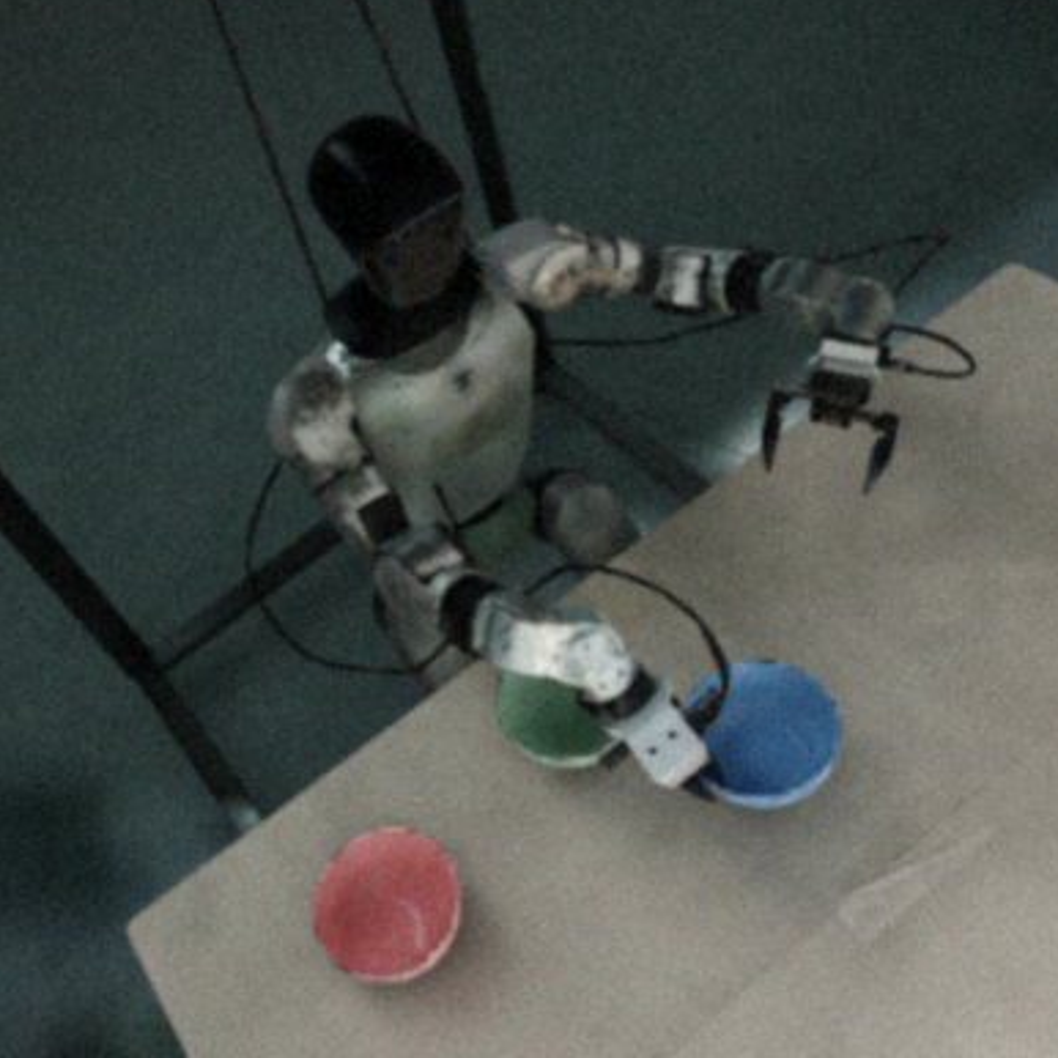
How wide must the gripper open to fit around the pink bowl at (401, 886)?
approximately 13 cm

